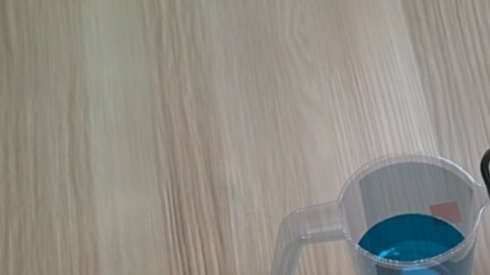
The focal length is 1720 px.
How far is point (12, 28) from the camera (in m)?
1.348
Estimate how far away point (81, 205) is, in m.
1.226
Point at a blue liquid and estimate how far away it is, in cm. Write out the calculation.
Pixel: (396, 238)
Edges: (280, 224), (475, 246)
Size in the image = √((475 - 280)² + (246 - 224)²) = 196 px
Physical size ≈ 12.6 cm
Depth = focal length · physical size / size in the image = 1720 · 12.6 / 196 = 110.6 cm
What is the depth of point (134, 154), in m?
1.254
